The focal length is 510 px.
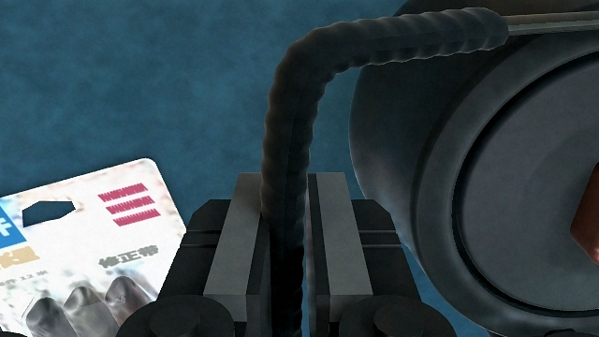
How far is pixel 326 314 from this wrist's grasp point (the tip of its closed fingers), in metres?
0.031

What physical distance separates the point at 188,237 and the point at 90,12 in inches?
7.06

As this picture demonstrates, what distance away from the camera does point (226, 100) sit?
0.240 metres

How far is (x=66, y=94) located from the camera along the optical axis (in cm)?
23.8

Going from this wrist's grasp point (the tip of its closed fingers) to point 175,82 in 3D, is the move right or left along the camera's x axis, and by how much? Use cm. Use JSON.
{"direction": "left", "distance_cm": 5.5}

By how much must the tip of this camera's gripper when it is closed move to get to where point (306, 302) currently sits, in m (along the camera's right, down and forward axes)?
(0.005, 0.063, 0.198)

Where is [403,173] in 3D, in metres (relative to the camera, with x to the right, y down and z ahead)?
(0.022, 0.001, 0.109)

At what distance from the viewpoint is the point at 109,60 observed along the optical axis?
0.759ft

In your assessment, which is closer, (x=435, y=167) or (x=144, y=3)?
(x=435, y=167)

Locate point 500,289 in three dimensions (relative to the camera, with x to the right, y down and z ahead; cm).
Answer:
(4.5, 2.7, 11.4)

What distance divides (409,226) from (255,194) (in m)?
0.041

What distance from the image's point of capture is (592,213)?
0.324 feet

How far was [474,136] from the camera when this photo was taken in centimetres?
9.8

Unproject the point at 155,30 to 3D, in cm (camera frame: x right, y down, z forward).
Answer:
(-6.3, -6.1, 22.6)

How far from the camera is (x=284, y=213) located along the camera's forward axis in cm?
7.1

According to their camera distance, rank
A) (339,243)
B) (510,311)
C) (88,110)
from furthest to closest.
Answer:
(88,110)
(510,311)
(339,243)

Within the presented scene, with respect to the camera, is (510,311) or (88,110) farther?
(88,110)

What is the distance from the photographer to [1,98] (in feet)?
0.783

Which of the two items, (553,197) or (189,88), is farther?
(189,88)

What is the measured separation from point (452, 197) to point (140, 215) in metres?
0.195

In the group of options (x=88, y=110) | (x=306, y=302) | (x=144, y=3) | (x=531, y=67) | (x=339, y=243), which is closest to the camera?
(x=339, y=243)

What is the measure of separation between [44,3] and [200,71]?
7.1cm

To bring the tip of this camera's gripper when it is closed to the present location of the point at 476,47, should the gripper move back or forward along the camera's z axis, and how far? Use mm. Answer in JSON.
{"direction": "back", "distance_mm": 21}

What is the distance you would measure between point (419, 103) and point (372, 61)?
1.66 inches

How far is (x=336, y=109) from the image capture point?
242 mm

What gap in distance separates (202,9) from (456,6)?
13.6 cm

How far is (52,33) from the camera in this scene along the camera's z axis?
226 millimetres
